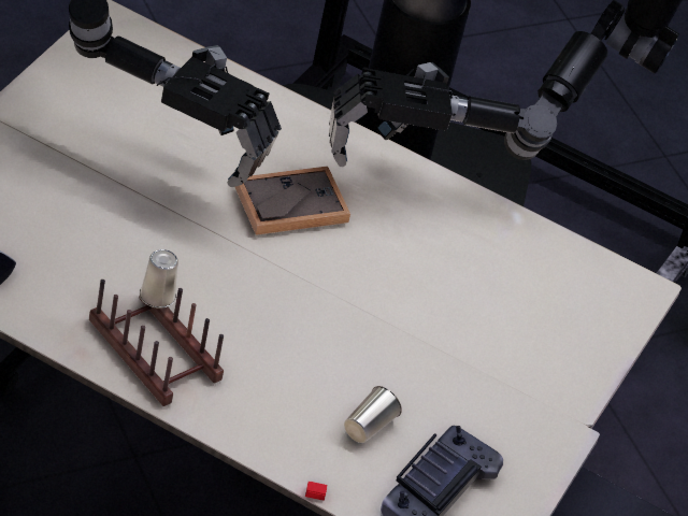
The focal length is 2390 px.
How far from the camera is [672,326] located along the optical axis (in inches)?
204.45

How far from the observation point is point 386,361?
12.858ft

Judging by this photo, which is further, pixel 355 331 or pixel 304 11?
pixel 304 11

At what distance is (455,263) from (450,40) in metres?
0.475

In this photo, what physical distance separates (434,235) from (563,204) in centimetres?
131.0

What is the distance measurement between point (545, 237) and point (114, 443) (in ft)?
3.402

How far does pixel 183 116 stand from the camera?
4.254 meters

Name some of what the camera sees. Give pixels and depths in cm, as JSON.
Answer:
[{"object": "silver metal cup", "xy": [165, 263], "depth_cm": 384.0}, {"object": "dark red wooden rack", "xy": [173, 327], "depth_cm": 386.2}, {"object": "dark gray game controller", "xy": [447, 463], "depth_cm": 374.7}]

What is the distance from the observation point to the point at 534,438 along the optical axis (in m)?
3.855

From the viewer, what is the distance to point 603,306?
4092mm

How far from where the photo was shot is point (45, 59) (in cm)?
430.0

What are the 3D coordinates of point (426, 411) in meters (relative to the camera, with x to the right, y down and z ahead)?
(0.133, 0.247, 3.857)

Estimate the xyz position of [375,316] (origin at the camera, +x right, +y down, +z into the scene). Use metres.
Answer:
(0.053, 0.098, 3.987)

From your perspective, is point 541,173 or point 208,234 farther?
point 541,173

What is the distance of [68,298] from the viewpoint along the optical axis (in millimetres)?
3901

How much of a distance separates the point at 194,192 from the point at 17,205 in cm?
30.6

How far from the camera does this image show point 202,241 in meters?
4.044

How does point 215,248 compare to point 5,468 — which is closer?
point 215,248
